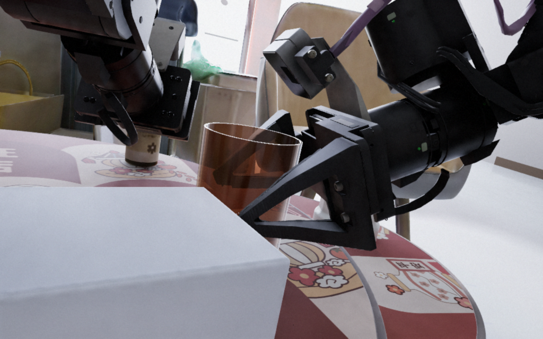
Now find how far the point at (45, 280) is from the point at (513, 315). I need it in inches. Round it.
about 51 inches
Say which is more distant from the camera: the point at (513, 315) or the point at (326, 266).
the point at (513, 315)
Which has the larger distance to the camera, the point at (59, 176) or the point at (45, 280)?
the point at (59, 176)
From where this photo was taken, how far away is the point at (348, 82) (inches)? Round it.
about 10 inches
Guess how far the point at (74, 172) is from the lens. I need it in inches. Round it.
about 16 inches
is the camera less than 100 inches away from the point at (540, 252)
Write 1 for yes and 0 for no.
1
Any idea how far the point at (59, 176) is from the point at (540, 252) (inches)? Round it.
about 73 inches
